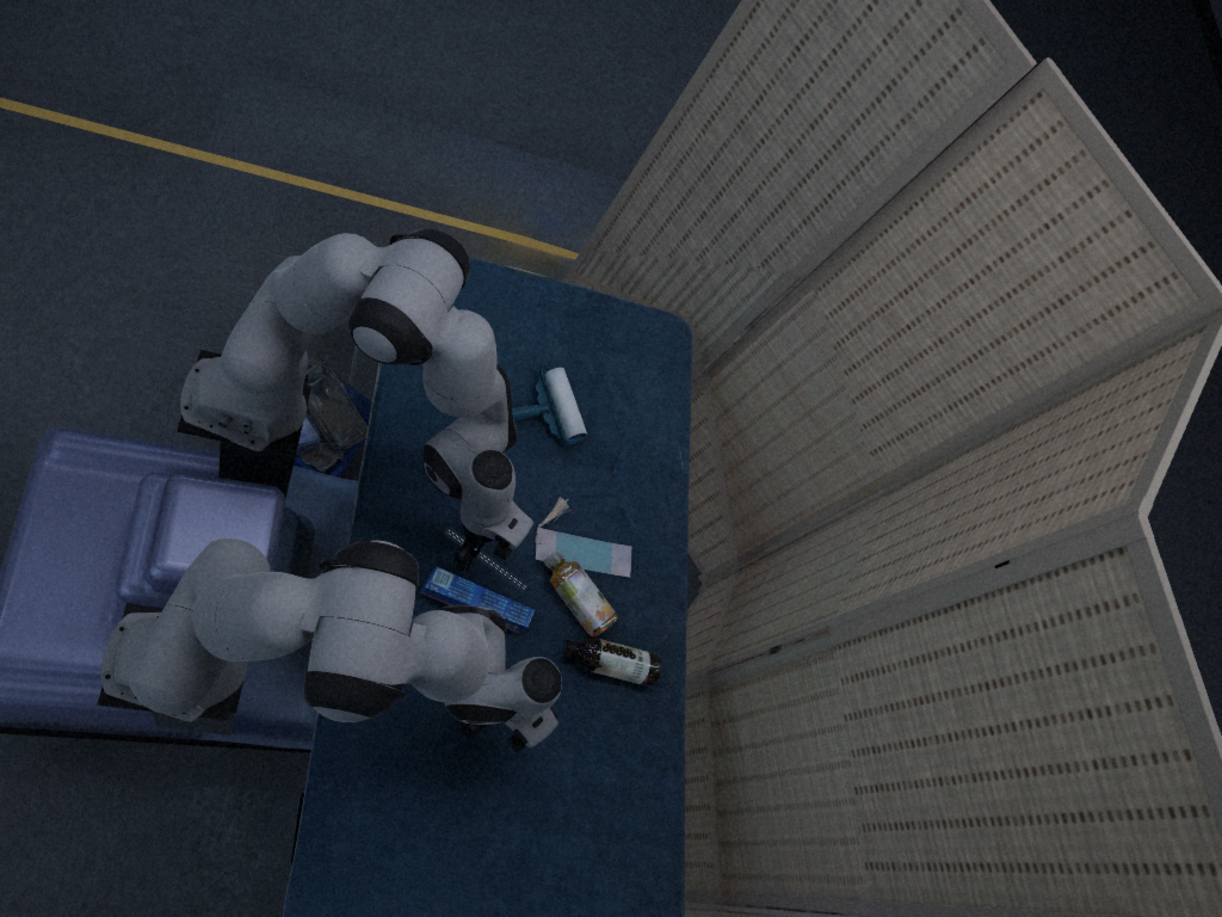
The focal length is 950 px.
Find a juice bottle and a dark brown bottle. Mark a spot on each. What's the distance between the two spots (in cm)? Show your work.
Juice bottle: pixel (592, 605), depth ≈ 187.9 cm
Dark brown bottle: pixel (610, 654), depth ≈ 184.6 cm
Difference across the image ≈ 9.7 cm
Depth difference = 187.9 - 184.6 = 3.3 cm
Distance = √(difference across the image² + depth difference²) = √(9.7² + 3.3²) = 10.2 cm
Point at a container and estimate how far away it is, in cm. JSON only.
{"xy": [329, 399], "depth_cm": 245.7}
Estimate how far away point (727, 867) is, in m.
2.09
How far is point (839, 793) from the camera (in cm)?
174.3
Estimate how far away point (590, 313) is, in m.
2.21
